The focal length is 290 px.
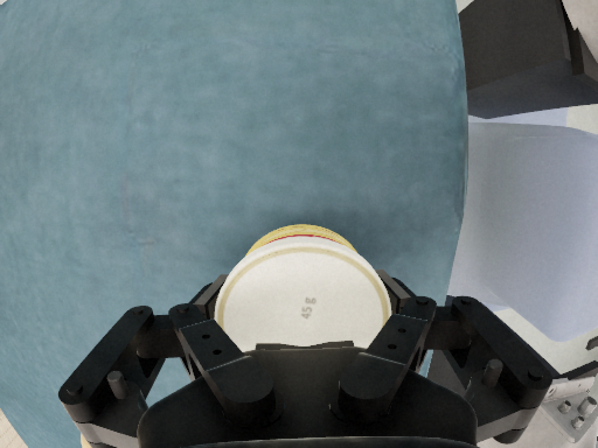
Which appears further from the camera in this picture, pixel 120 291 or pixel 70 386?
pixel 120 291

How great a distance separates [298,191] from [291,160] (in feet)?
0.07

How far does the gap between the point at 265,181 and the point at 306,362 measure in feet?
0.40

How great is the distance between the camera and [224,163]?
0.17m

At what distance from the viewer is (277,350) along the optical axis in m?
0.08

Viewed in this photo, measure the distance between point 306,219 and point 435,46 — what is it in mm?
149

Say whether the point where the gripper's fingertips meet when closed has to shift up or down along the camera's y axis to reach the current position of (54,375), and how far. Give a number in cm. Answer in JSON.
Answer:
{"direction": "down", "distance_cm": 14.5}

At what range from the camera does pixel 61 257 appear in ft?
0.61

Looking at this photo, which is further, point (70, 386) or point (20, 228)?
point (20, 228)

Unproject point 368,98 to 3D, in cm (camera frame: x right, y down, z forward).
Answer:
(4.3, -7.8, 16.3)

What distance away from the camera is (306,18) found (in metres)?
0.15

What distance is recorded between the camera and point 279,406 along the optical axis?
5.8 cm

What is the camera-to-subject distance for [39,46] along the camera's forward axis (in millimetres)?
146

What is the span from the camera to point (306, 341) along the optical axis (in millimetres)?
116

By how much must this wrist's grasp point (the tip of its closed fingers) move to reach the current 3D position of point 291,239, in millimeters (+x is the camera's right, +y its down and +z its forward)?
(-5, -28, -41)

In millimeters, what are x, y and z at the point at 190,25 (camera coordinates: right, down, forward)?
(-72, -133, 151)

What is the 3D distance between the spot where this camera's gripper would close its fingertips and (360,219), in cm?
5.9

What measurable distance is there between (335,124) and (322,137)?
0.037 ft

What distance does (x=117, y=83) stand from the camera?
159mm

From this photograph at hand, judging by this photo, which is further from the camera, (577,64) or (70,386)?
(577,64)

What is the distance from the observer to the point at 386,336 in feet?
0.25

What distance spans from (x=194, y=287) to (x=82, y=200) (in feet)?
0.37

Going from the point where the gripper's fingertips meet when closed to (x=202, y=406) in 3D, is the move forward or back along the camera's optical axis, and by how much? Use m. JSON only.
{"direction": "back", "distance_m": 0.095}

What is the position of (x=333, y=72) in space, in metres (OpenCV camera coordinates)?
(0.021, -0.093, 0.160)

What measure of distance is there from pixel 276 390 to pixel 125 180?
17.5cm
